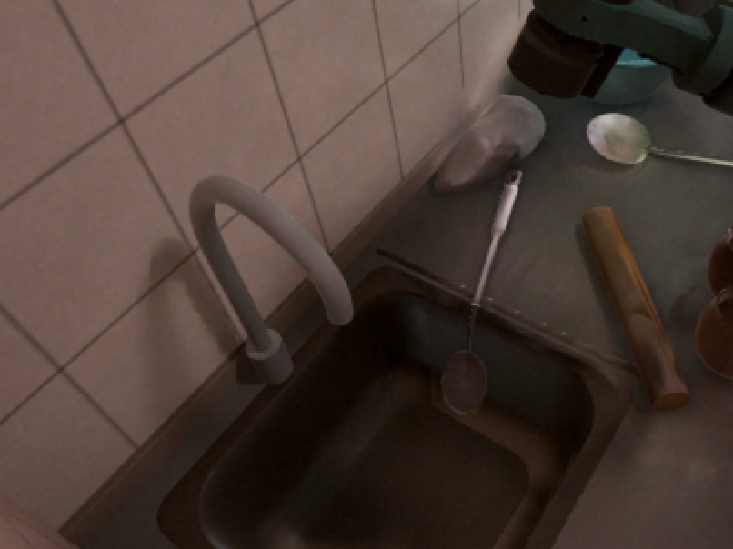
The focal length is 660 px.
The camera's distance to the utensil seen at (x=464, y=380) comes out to 30.6 inches.
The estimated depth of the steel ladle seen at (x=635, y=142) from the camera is 36.5 inches.
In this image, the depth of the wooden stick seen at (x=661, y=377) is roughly 25.7 inches.
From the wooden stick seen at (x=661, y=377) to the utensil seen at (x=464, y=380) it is 8.7 inches.
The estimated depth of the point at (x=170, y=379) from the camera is 27.5 inches.
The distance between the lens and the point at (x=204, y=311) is 27.6 inches.
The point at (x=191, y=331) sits 27.4 inches from the camera.
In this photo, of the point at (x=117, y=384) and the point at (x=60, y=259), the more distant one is the point at (x=117, y=384).
